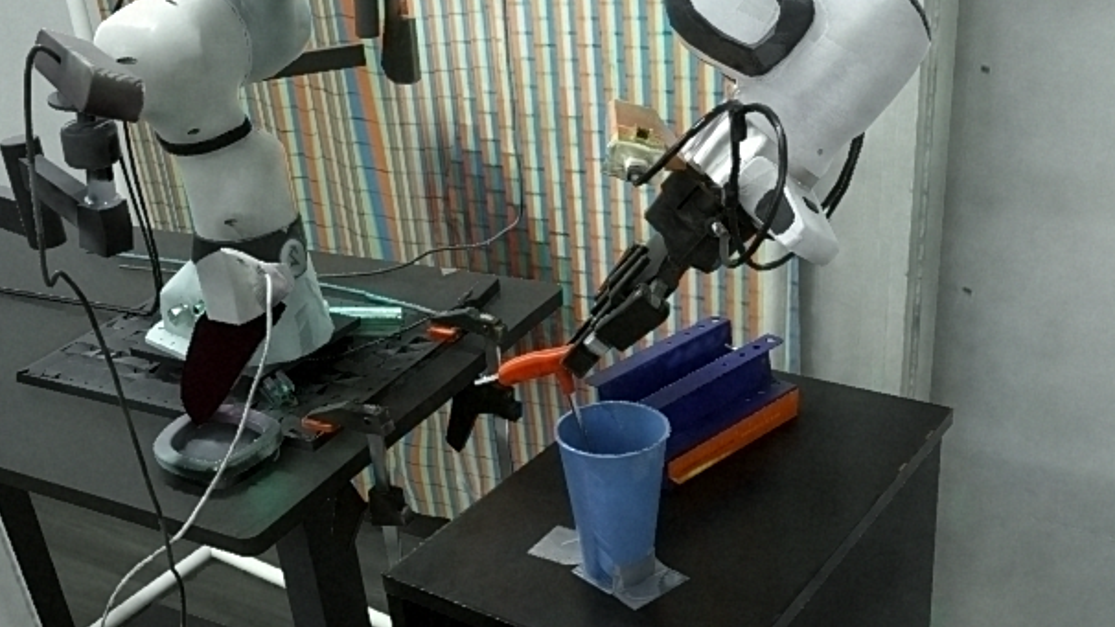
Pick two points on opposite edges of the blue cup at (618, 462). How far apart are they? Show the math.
Physical size ≈ 13.1 cm
Endpoints: (605, 402), (641, 558)
Size in pixels = sqrt((641 - 605)^2 + (558 - 402)^2) = 160 px
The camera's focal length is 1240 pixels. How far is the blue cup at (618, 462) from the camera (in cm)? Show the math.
Depth = focal length * physical size / size in pixels = 1240 * 13.1 / 160 = 101.5 cm
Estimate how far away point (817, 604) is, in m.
1.070
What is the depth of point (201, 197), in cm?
127.7
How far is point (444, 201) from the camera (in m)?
2.334
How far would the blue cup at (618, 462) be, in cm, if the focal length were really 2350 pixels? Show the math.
Depth = focal length * physical size / size in pixels = 2350 * 13.1 / 160 = 192.4 cm
